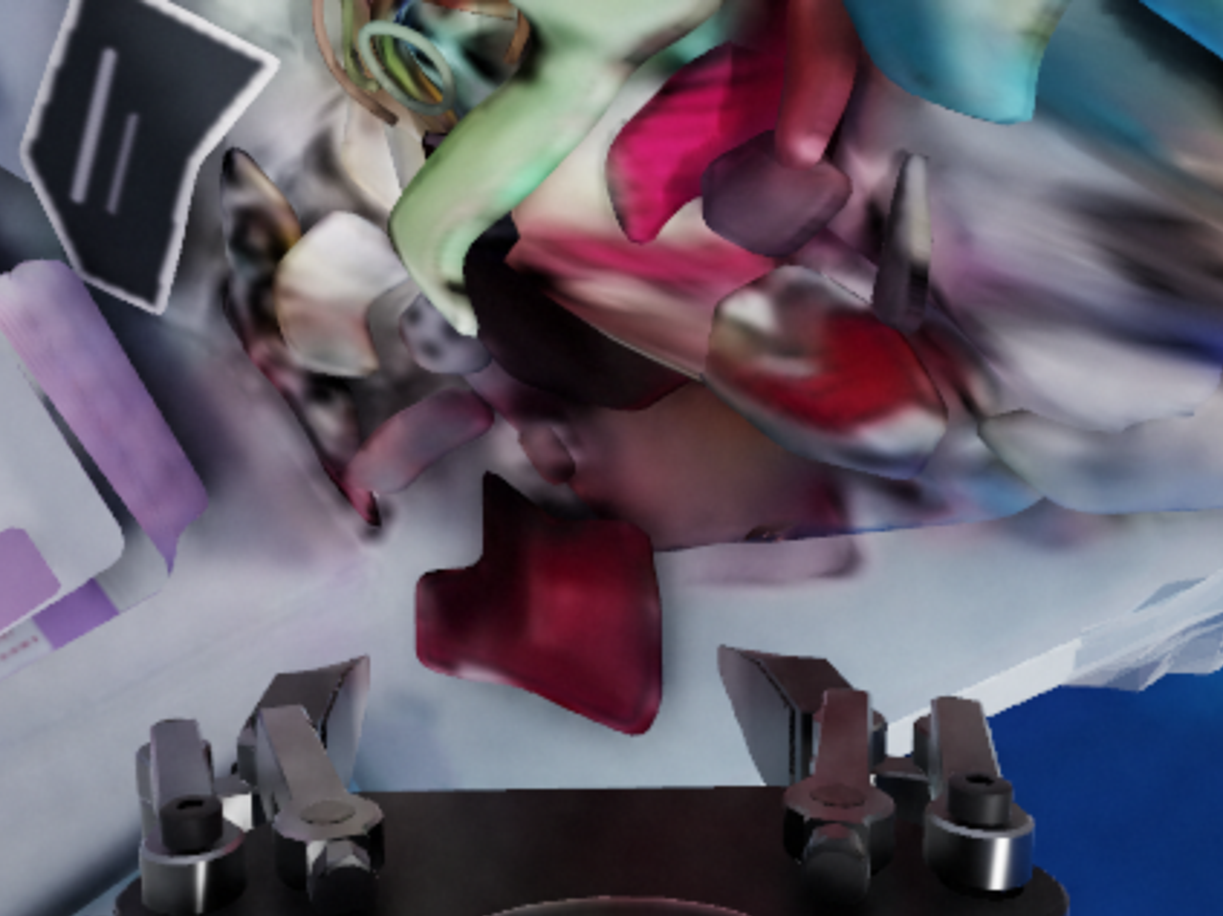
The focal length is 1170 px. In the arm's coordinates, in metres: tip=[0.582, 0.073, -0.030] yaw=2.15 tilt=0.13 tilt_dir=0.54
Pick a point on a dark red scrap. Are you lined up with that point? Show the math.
Dark red scrap: at (545, 599)
Spot straight below the gripper: (537, 584)
Error right in the picture: about 0.001 m
Error up in the picture: about -0.003 m
Picture right, in the arm's axes = (cos(yaw), sin(yaw)) = (cos(2.15), sin(2.15)) = (-0.547, 0.837)
Picture up, in the arm's axes = (-sin(yaw), cos(yaw)) = (-0.837, -0.547)
Move = error right * picture right + error up * picture up = 0.001 * (-0.547, 0.837) + (-0.003) * (-0.837, -0.547) = (0.002, 0.002) m
Goal = tip + move = (0.582, 0.073) + (0.002, 0.002) = (0.584, 0.075) m
Length of the move = sqrt(0.002^2 + 0.002^2) = 0.003 m
Lined up (within 0.02 m)? 0.003 < 0.02, so yes
